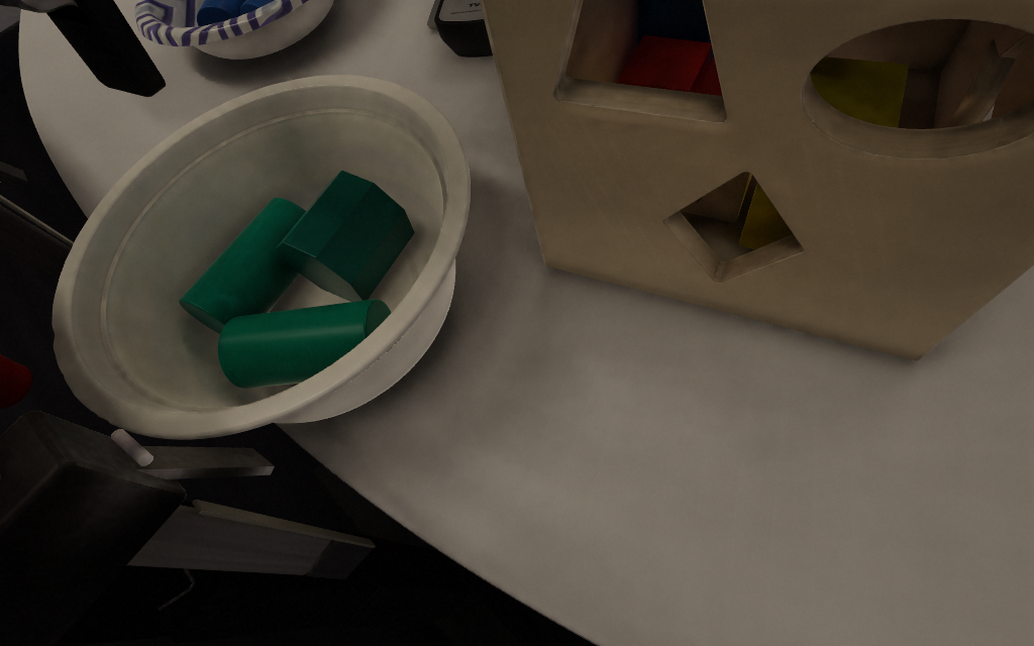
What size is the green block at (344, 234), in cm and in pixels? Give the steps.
Real size ≈ 4.0 cm
Endpoints: (310, 206), (388, 270)
Size in the image = √((388 − 310)² + (270 − 206)²) = 101 px
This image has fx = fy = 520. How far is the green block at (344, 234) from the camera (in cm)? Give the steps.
Depth = focal length × real size / size in the image = 520 × 4.0 / 101 = 20.6 cm
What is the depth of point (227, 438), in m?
1.080
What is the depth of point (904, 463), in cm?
16.3
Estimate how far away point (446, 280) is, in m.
0.190
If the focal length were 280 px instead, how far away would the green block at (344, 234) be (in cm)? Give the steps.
Depth = focal length × real size / size in the image = 280 × 4.0 / 101 = 11.1 cm
